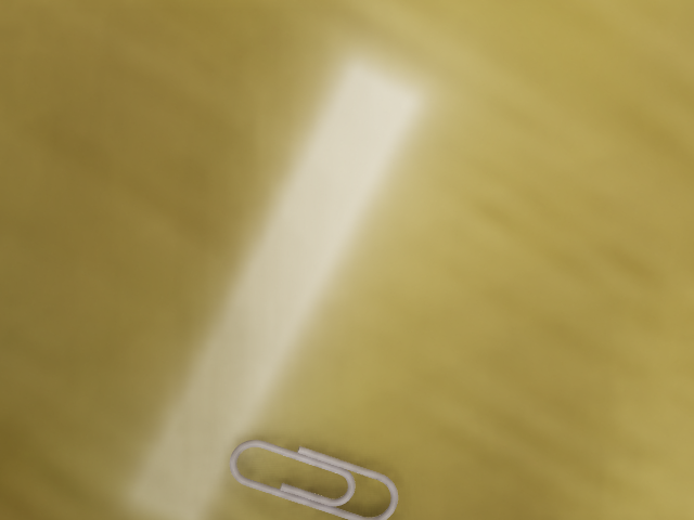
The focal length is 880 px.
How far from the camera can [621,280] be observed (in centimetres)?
14.6

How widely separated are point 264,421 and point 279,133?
0.152ft

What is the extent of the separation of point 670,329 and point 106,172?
0.096 m

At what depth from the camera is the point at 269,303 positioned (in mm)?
140

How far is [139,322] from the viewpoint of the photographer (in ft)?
0.452

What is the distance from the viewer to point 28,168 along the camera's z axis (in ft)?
0.436

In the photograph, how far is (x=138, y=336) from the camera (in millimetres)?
138

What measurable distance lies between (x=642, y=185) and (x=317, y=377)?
0.062 meters

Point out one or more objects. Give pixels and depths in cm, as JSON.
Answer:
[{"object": "white paper clip", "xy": [326, 465], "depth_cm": 14.2}]

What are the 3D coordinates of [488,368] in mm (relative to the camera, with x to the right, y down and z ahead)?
(24, 18, 145)

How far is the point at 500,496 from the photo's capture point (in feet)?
0.487

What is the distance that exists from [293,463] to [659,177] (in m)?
0.077

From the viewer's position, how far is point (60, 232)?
0.442 feet

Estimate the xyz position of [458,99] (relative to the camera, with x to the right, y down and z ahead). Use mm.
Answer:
(18, -26, 139)

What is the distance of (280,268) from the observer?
139 mm
